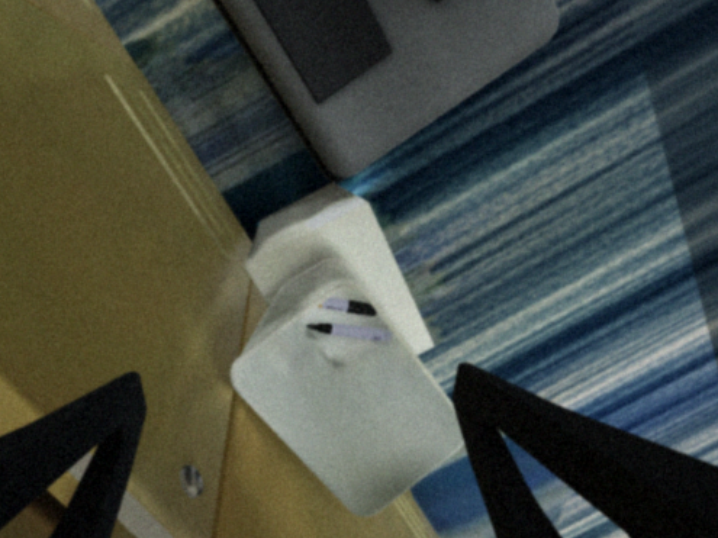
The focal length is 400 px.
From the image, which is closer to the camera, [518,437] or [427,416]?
[518,437]

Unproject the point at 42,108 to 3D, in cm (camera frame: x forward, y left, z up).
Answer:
(29.8, 25.7, 13.0)

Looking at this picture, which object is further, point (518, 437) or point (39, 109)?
point (39, 109)

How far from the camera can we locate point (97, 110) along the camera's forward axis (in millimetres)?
411

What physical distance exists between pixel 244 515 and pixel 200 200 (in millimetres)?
489

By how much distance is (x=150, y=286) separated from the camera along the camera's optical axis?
12.32 inches

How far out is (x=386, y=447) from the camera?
1.542 ft

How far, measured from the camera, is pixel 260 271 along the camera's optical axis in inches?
20.68

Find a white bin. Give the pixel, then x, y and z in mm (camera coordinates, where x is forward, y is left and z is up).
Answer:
(360, 437), at (492, 2, -207)

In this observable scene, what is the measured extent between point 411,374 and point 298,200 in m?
0.52

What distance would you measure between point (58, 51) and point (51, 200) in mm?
265

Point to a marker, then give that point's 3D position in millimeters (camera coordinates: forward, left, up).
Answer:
(340,332), at (551, 30, -89)

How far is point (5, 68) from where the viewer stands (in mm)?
275

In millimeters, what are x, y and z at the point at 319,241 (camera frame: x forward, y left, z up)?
(531, 56, 36)

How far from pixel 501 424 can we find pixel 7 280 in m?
0.22

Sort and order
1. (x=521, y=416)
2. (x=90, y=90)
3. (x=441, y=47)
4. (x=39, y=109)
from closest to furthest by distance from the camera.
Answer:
1. (x=521, y=416)
2. (x=39, y=109)
3. (x=90, y=90)
4. (x=441, y=47)

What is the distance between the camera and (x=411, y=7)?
662 millimetres

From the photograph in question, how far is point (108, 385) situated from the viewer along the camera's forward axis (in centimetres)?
9.1

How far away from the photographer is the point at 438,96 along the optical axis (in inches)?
28.04
